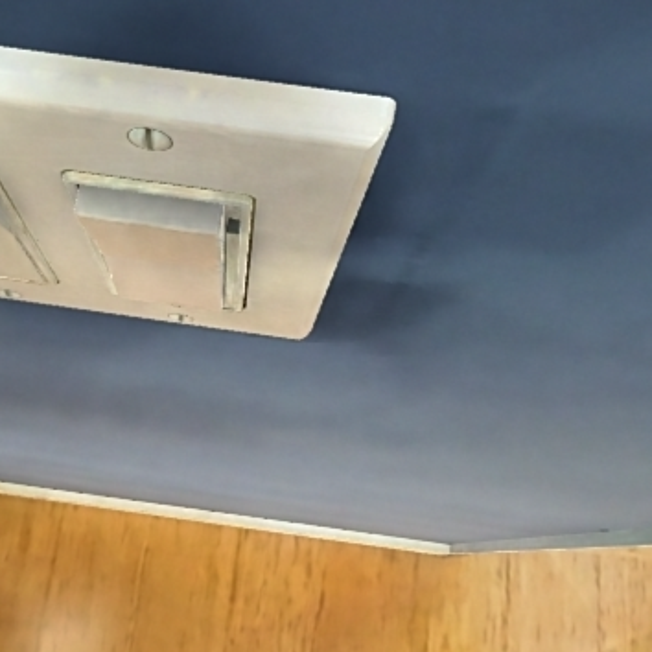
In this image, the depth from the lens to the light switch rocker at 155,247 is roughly 153 mm.
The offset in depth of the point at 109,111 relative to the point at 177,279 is -61 mm.
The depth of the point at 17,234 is 163 mm.
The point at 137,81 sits 113 mm from the camera.
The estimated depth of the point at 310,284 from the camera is 177 mm.
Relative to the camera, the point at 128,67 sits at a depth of 113 mm.
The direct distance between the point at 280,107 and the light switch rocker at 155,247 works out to 49 mm.
